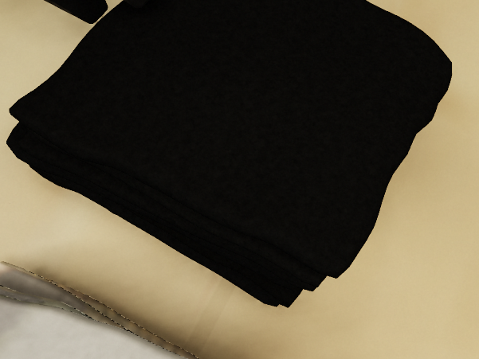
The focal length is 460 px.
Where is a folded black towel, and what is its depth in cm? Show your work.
Pixel: (312, 120)
Opposite edges: (106, 14), (395, 170)
Span in the image = √((395 − 106)² + (170 − 14)²) = 328 px
Real span ≈ 16.3 cm
Distance from the camera = focal length × real span ÷ span in the image = 460 × 16.3 ÷ 328 = 22.9 cm
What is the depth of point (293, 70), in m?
0.23
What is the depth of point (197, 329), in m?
0.27
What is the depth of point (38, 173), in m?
0.28
